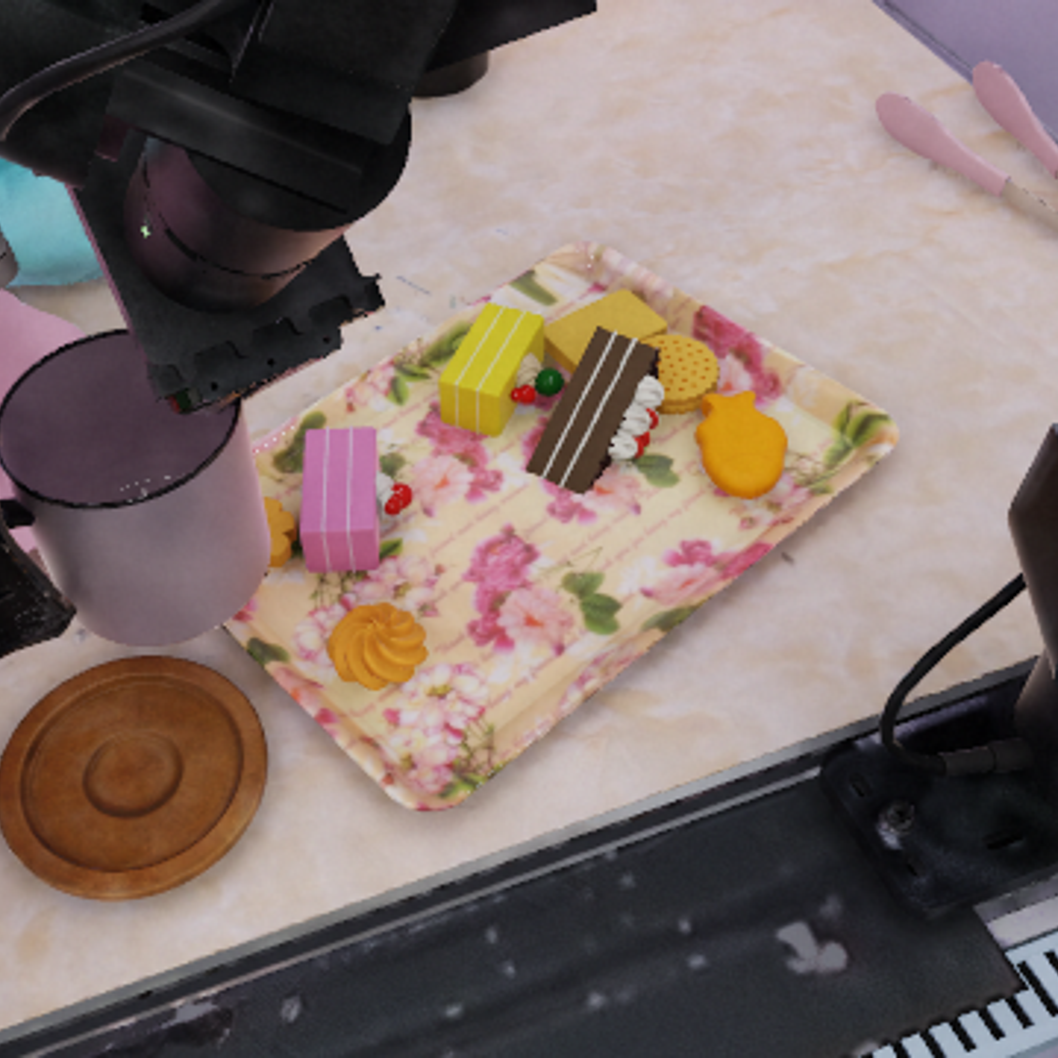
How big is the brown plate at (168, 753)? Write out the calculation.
Actual size ≈ 11.0 cm
Edges: (6, 841), (258, 715)
Size in pixels = √((258 − 6)² + (841 − 715)²) = 282 px
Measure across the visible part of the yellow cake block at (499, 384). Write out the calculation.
Actual size ≈ 7.0 cm
Edges: (470, 431), (543, 315)
Size in pixels = √((543 − 470)² + (431 − 315)²) = 137 px
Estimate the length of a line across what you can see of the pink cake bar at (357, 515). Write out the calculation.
Actual size ≈ 6.9 cm
Edges: (357, 426), (357, 569)
Size in pixels = 569 − 426 = 143 px
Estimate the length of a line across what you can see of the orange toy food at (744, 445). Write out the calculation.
Actual size ≈ 4.0 cm
Edges: (697, 445), (786, 445)
Size in pixels = 786 − 697 = 89 px
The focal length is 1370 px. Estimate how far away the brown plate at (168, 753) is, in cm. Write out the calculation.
Distance from the camera = focal length × actual size ÷ size in pixels = 1370 × 11.0 ÷ 282 = 53.4 cm
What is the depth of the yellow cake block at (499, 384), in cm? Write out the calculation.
Distance from the camera = focal length × actual size ÷ size in pixels = 1370 × 7.0 ÷ 137 = 70.0 cm
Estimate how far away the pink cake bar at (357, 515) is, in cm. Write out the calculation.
Distance from the camera = focal length × actual size ÷ size in pixels = 1370 × 6.9 ÷ 143 = 66.1 cm
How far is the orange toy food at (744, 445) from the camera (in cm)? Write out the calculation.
Distance from the camera = focal length × actual size ÷ size in pixels = 1370 × 4.0 ÷ 89 = 61.6 cm
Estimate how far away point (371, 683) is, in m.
0.578
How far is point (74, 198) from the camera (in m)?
0.414
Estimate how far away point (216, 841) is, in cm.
52.9
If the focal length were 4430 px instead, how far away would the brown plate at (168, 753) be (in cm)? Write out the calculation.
Distance from the camera = focal length × actual size ÷ size in pixels = 4430 × 11.0 ÷ 282 = 172.8 cm
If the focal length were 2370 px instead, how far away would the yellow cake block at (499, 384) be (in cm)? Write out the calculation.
Distance from the camera = focal length × actual size ÷ size in pixels = 2370 × 7.0 ÷ 137 = 121.1 cm
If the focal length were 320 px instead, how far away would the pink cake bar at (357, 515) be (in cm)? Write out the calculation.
Distance from the camera = focal length × actual size ÷ size in pixels = 320 × 6.9 ÷ 143 = 15.4 cm
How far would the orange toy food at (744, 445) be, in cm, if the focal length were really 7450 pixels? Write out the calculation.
Distance from the camera = focal length × actual size ÷ size in pixels = 7450 × 4.0 ÷ 89 = 334.8 cm
